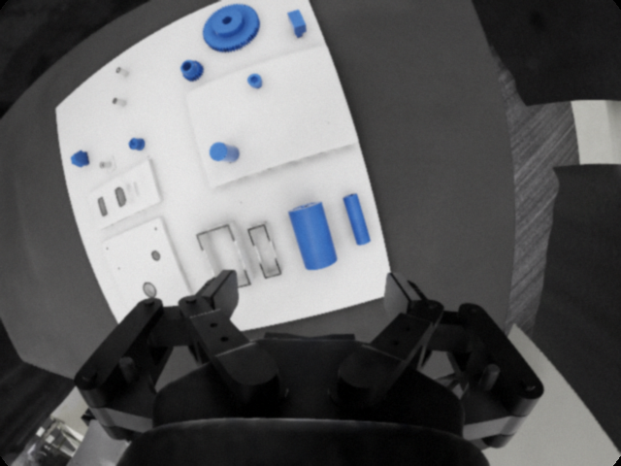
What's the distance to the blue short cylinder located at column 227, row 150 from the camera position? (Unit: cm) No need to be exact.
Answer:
Approximately 20 centimeters.
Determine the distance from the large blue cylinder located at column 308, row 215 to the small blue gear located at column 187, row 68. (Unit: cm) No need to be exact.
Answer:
Approximately 20 centimeters.
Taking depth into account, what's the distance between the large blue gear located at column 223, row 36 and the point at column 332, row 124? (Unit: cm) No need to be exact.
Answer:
Approximately 15 centimeters.
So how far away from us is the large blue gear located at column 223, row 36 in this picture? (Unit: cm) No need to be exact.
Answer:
Approximately 21 centimeters.
